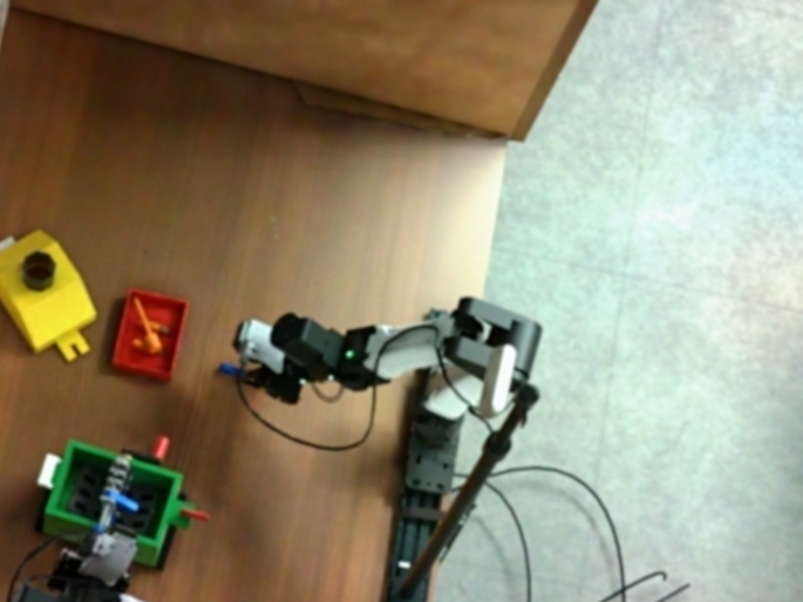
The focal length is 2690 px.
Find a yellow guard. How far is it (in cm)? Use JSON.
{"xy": [62, 310], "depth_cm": 397.9}
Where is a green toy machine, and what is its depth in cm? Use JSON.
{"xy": [127, 471], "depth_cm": 383.2}
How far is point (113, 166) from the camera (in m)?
4.12
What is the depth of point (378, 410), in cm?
403.8
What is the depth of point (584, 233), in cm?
500.2
